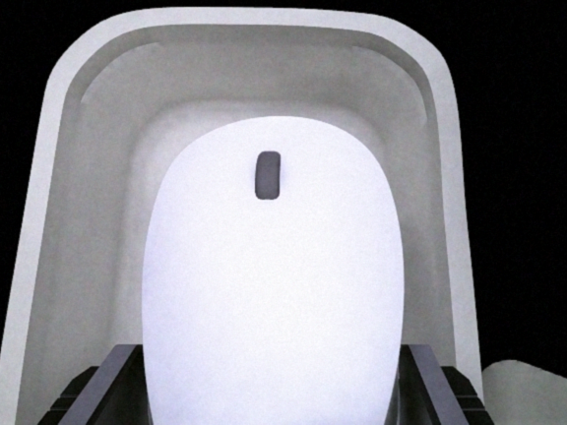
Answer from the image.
A string stretched from the white mouse at (270, 324) to pixel (299, 56) would measure 10.0 cm.
distance from pixel (275, 198) to pixel (166, 81) is roughly 8.6 cm
Seen from the camera, the white mouse at (270, 324) lies at a depth of 8.9 cm.
